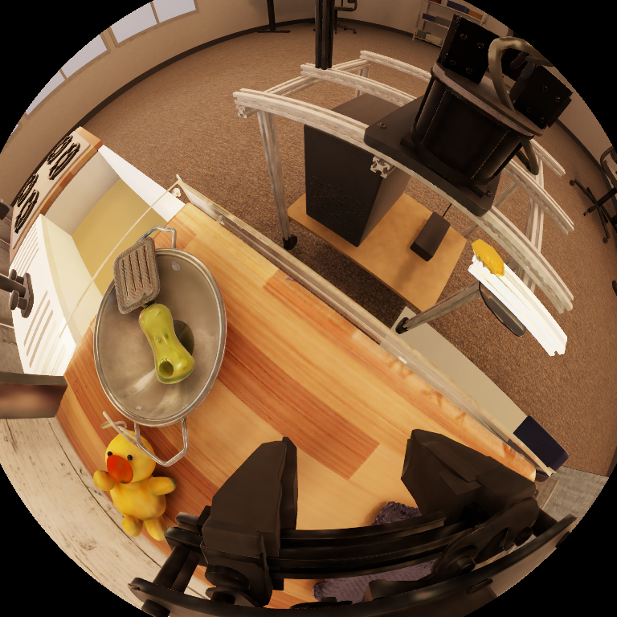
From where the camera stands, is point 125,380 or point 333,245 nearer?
point 125,380

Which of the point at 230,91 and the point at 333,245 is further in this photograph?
the point at 230,91

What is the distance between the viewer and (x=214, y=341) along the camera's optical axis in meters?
0.13

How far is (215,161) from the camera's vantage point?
864mm

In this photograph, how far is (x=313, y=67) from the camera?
243mm

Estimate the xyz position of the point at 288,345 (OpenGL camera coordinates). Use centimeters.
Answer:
(-1.2, -2.2, -13.6)

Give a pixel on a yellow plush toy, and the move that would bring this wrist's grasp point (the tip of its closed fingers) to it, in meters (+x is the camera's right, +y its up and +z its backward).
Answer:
(135, 495), offset (-0.123, -0.057, -0.011)

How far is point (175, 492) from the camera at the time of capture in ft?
0.36

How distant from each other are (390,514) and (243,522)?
0.391 feet

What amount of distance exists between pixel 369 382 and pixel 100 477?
173 millimetres

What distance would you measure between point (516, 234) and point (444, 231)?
40.7cm

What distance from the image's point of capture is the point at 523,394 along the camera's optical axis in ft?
1.95

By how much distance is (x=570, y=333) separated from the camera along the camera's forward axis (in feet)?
2.11

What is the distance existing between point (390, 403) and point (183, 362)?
119 mm

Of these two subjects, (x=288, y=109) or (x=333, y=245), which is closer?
(x=288, y=109)

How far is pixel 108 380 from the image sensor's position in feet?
0.34

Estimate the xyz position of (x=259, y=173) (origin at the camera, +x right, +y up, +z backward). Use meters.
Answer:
(-0.194, 0.540, -0.831)

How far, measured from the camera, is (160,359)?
11.0cm
